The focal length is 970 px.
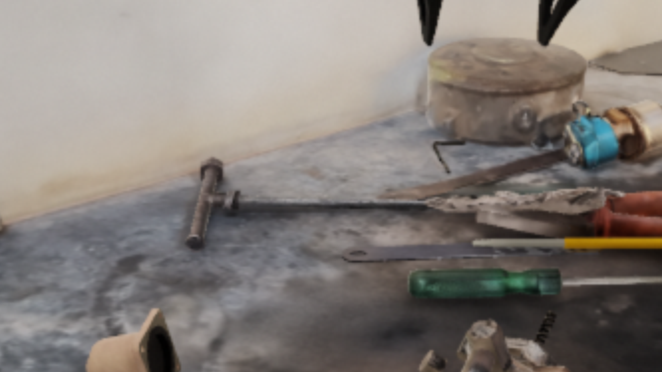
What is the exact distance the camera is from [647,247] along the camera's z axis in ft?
2.247

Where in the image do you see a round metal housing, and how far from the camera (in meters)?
(480, 76), 0.873 meters

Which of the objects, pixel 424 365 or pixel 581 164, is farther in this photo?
pixel 581 164

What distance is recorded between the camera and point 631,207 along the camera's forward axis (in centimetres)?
72.8

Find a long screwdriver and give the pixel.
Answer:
(531, 279)

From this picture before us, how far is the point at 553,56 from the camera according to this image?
92.6cm

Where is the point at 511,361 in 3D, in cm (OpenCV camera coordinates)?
(8.8, 8.6, 46.8)

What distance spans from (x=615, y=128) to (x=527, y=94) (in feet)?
0.286

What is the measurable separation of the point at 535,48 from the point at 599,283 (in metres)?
0.377

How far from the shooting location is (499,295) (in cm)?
62.8

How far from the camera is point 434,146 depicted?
879 mm

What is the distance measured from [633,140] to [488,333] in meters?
0.428

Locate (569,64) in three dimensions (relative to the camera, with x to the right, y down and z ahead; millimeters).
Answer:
(225, -114, 904)

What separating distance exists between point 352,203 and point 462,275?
150 mm

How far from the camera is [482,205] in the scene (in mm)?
714

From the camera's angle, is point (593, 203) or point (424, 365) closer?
point (424, 365)

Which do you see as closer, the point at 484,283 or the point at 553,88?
the point at 484,283

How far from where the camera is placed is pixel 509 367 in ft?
1.539

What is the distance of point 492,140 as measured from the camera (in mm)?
887

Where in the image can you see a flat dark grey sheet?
(651, 56)
